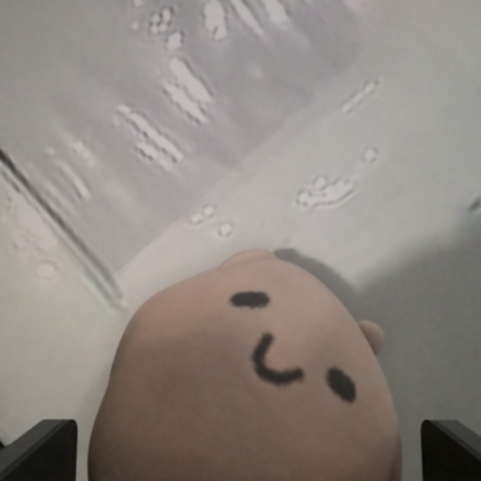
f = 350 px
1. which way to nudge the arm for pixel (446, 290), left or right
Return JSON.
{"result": "right"}
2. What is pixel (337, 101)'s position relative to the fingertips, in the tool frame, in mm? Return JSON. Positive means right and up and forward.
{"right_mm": 42, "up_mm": 122, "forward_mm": 54}
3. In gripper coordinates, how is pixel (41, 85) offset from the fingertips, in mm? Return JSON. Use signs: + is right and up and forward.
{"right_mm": -93, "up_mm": 131, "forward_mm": 56}
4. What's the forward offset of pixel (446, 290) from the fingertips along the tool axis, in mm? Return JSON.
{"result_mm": 56}
